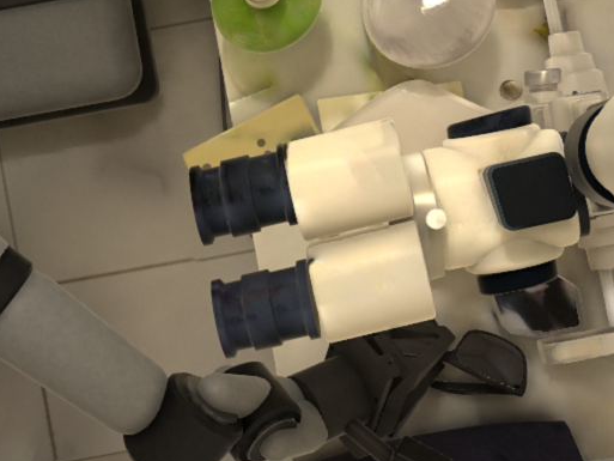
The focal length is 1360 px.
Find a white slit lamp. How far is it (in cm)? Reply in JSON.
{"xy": [553, 165], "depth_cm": 68.7}
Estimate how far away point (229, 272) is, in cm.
196.2
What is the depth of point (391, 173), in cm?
68.6
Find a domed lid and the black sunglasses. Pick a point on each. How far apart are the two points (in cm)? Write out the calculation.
Domed lid: pixel (403, 14), depth ≈ 104.2 cm
Black sunglasses: pixel (492, 355), depth ≈ 111.0 cm
Offset in the image plane ≈ 28.2 cm
Depth offset = 111.0 - 104.2 = 6.8 cm
Total distance = √(offset in the image plane² + depth offset²) = √(28.2² + 6.8²) = 29.0 cm
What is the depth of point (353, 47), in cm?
114.4
